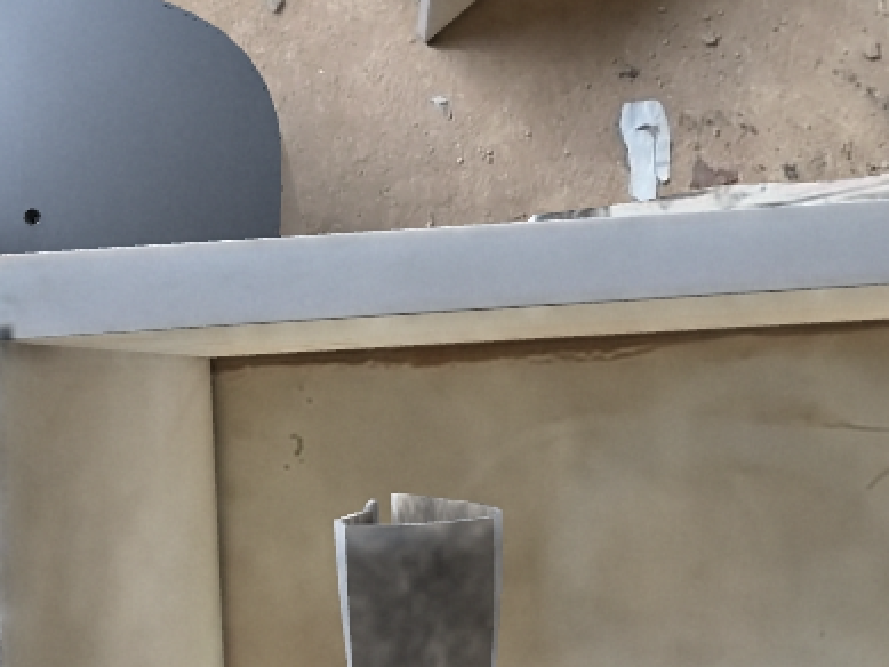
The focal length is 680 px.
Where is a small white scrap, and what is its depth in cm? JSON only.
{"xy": [641, 142], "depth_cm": 91.9}
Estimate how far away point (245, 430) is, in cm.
35.7
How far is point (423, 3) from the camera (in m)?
0.845
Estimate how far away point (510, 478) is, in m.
0.356
